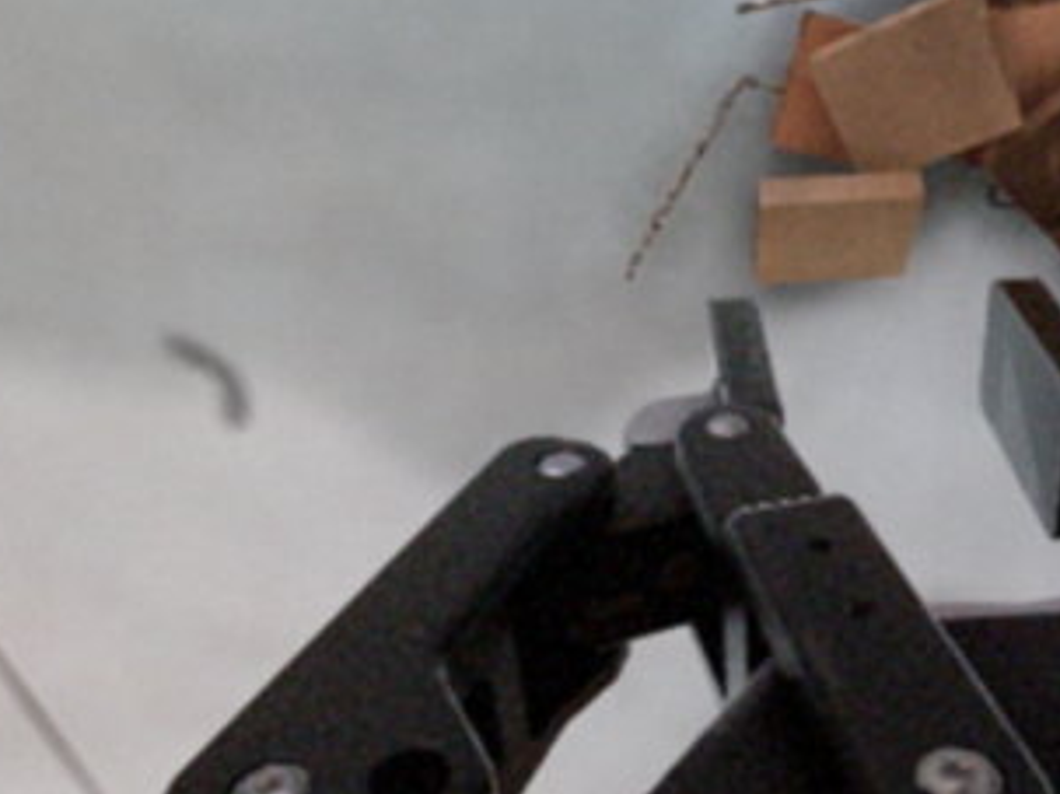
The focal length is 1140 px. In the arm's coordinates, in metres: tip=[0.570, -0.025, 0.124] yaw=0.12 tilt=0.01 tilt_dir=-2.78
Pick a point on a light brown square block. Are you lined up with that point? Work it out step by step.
Light brown square block: at (865, 239)
Going straight down, the gripper lands at: (831, 251)
Gap right in the picture ≈ 0.005 m
Gap up in the picture ≈ 0.002 m
Picture right, in the arm's axes = (cos(yaw), sin(yaw)) = (cos(0.12), sin(0.12)) = (0.993, 0.120)
Picture up, in the arm's axes = (-sin(yaw), cos(yaw)) = (-0.120, 0.993)
Move = gap right * picture right + gap up * picture up = 0.005 * (0.993, 0.120) + 0.002 * (-0.120, 0.993) = (0.005, 0.003) m
Target = tip + move = (0.570, -0.025) + (0.005, 0.003) = (0.575, -0.022) m
Length of the move = sqrt(0.005^2 + 0.003^2) = 0.006 m
Lined up (within 0.02 m)? 0.006 < 0.02, so yes
